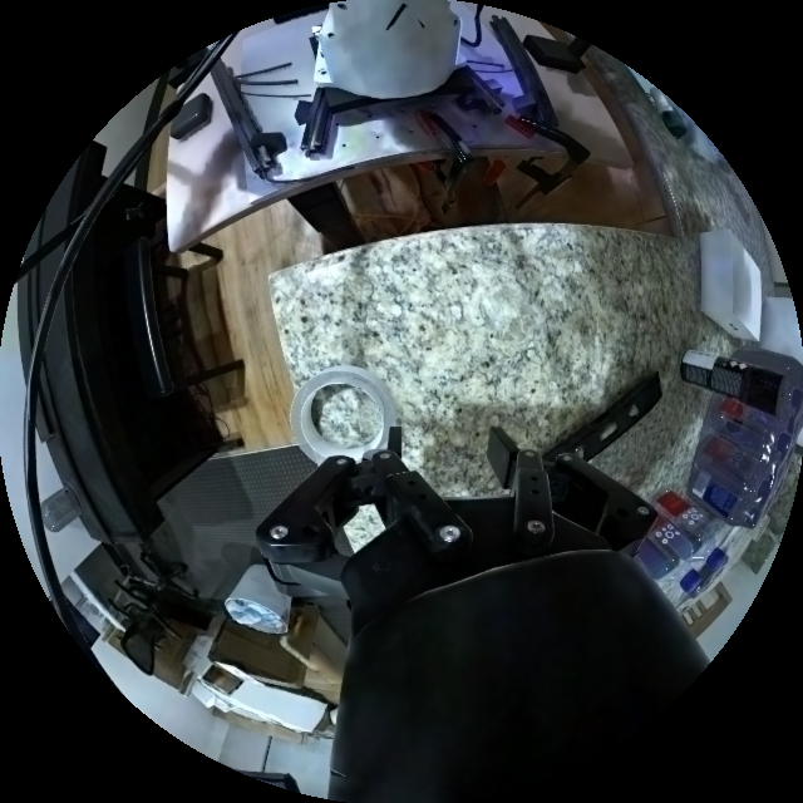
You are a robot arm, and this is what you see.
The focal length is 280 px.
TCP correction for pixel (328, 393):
101 mm left, 2 mm up
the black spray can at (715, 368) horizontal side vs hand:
right
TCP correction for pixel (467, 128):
50 mm right, 324 mm up
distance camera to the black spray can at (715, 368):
190 mm
